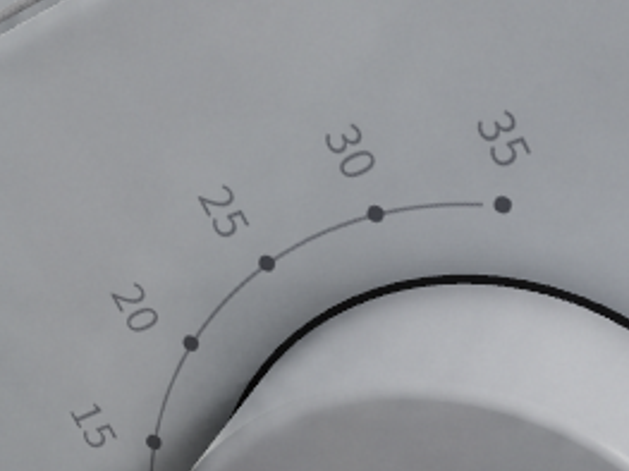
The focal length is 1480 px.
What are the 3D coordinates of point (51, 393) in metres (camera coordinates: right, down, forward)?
(-0.019, 0.011, 0.107)

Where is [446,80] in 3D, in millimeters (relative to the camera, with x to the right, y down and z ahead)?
(8, -10, 91)

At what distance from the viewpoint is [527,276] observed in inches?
3.70

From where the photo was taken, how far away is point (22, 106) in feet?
0.33

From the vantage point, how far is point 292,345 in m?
0.10

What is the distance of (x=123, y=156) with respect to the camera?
9.9 centimetres

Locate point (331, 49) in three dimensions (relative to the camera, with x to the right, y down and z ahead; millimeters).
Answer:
(1, -12, 93)

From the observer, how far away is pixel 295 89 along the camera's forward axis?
94mm

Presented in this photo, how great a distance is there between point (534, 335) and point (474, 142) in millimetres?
13

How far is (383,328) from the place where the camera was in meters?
0.09

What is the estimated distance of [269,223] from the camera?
0.321 feet

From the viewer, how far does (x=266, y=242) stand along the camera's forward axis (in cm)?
9.8

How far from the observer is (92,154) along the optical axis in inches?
3.93
